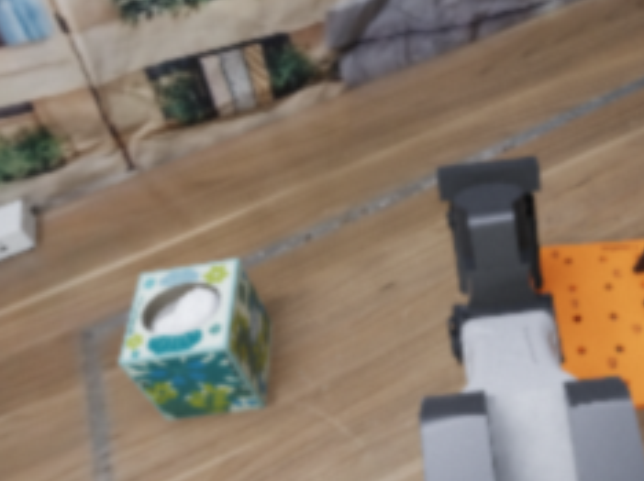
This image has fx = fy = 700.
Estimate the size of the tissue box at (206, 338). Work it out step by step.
True size: about 17.1 cm
Endpoints: (121, 350), (272, 330)
Size in pixels = sqrt((272 - 121)^2 + (350 - 330)^2) = 152 px
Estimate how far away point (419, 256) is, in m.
0.880
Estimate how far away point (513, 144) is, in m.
1.000
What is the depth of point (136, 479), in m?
0.729
